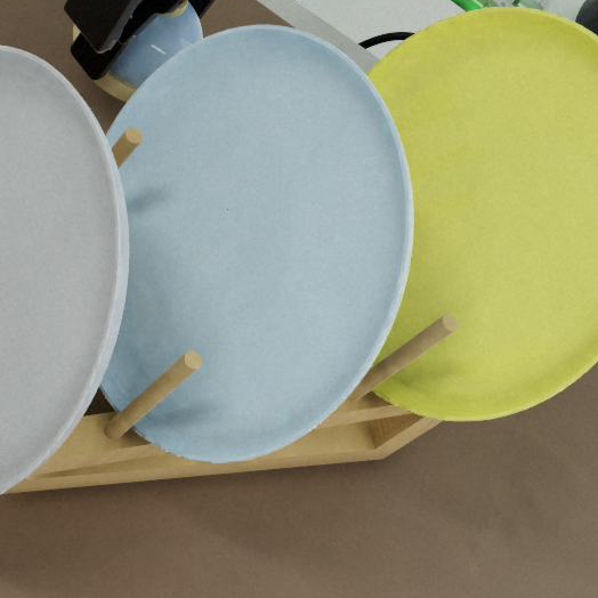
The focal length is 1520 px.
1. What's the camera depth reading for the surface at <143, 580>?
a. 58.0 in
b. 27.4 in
b
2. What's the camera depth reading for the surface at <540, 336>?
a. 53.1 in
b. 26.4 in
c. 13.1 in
b
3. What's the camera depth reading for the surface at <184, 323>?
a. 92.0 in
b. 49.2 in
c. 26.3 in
c
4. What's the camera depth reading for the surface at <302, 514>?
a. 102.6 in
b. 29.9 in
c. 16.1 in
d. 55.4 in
b
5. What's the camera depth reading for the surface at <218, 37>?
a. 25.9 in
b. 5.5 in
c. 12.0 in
a
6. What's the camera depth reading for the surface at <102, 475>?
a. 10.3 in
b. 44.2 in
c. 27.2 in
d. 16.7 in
c
